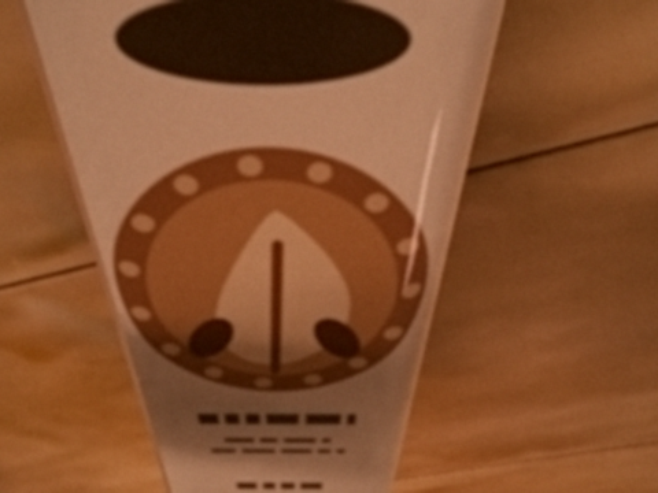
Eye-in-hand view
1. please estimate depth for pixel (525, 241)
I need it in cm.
17.1 centimeters.
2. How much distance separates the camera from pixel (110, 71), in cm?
7.0 centimeters or so.
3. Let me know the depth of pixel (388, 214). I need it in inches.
That's 3.4 inches.
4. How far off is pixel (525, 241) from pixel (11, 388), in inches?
6.7 inches or so.
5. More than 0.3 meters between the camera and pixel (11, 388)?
no
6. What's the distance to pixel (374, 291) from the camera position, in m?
The depth is 0.097 meters.
